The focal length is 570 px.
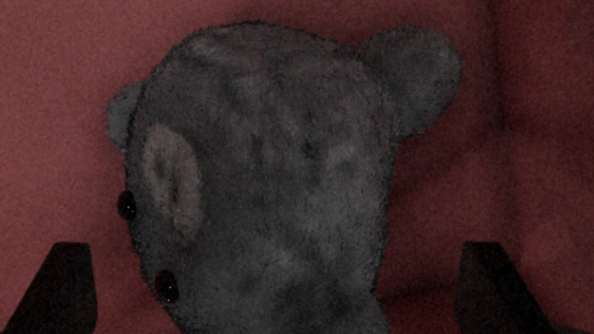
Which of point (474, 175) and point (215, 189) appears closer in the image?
point (215, 189)

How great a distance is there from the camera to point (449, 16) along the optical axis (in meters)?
0.189

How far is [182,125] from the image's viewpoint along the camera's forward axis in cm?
14.1

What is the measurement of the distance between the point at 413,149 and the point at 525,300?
0.103 metres

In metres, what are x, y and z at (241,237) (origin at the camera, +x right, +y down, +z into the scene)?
(-0.012, 0.016, 0.125)

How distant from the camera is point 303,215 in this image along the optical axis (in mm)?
123

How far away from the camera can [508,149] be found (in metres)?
0.208

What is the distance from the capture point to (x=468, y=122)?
206 millimetres

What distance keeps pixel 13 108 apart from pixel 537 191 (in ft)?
0.593

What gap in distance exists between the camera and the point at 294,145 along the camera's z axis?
126 millimetres

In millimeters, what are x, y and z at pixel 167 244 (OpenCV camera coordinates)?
(-35, 21, 149)

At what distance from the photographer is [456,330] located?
21.5 centimetres

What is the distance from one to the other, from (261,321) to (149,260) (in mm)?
43

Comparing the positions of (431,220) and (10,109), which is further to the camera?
(431,220)

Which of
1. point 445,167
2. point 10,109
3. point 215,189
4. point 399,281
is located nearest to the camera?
point 215,189

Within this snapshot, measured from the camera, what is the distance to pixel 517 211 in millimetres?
217

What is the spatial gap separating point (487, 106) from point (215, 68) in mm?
107
